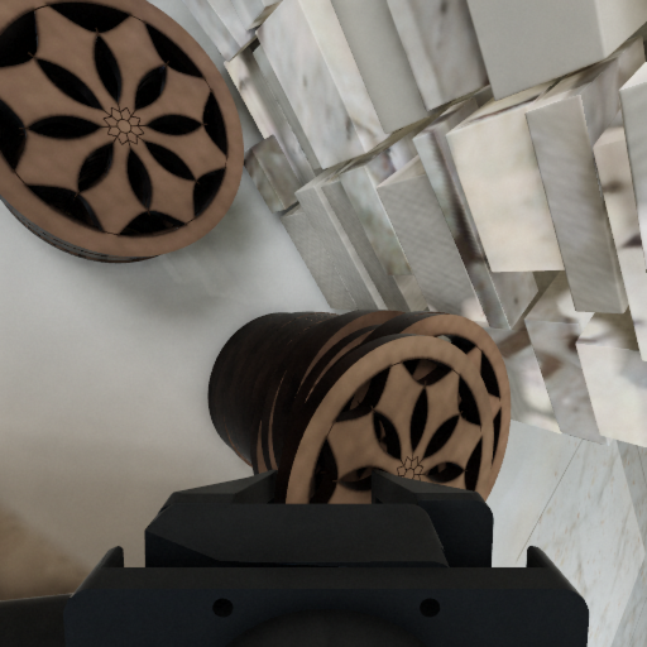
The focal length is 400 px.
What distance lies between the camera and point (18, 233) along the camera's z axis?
250mm

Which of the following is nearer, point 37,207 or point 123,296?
point 37,207

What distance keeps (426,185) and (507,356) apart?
0.154 meters

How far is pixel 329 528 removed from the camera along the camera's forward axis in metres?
0.098

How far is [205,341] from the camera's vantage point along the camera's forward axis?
1.069ft

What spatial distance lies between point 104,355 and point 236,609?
250 millimetres

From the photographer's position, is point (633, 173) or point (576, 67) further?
point (576, 67)

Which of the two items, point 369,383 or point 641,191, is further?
point 369,383

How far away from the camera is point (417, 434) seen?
200mm

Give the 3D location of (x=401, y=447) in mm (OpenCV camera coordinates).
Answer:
(37, 59, 190)

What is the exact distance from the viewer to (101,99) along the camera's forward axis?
0.205m

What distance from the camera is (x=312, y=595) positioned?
0.255 feet

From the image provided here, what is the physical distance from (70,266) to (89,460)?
0.136 m

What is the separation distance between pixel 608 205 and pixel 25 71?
263 millimetres

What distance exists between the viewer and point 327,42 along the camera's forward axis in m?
0.224

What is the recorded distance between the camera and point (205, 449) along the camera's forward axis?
1.094 feet

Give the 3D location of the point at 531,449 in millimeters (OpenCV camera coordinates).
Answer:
(341, 206, 662)
